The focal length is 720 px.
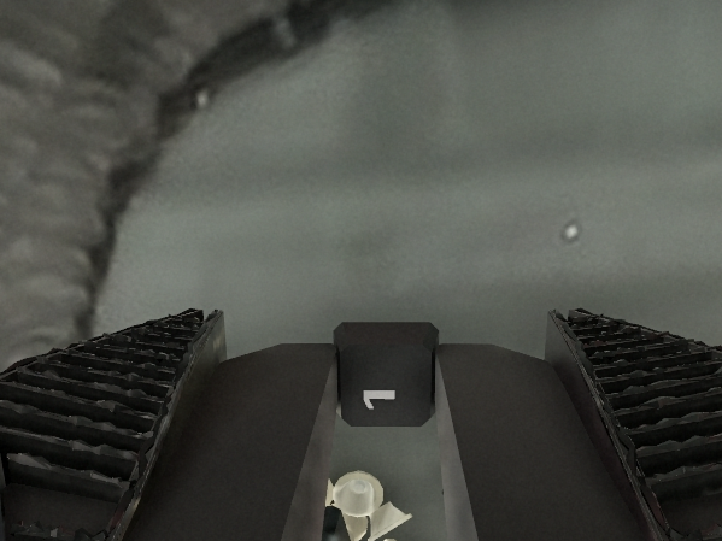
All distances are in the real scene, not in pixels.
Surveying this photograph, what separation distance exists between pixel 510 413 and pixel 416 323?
3.2 cm

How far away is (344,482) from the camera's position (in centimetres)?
15.4

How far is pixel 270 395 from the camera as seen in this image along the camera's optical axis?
8.9 cm

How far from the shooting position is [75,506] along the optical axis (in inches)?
2.43

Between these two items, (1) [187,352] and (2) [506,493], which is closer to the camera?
(2) [506,493]

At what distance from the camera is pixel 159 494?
6.3cm

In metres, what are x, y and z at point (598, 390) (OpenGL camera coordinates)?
(0.025, -0.013, -0.075)

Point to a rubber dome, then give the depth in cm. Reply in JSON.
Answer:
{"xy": [356, 493], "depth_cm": 15.8}

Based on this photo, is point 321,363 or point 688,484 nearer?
point 688,484

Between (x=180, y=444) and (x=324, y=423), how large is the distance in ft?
0.07

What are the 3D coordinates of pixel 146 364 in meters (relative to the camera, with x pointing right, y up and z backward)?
(-0.025, -0.011, -0.084)

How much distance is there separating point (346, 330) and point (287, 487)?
0.05 metres

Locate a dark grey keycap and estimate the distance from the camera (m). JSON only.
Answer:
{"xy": [394, 378], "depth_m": 0.108}

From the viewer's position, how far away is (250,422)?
80 millimetres

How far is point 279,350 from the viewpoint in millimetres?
109

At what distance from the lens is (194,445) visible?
74 mm

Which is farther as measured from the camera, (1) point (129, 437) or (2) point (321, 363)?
(2) point (321, 363)

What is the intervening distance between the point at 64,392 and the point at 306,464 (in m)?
0.03

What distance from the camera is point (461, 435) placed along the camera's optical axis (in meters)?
0.07
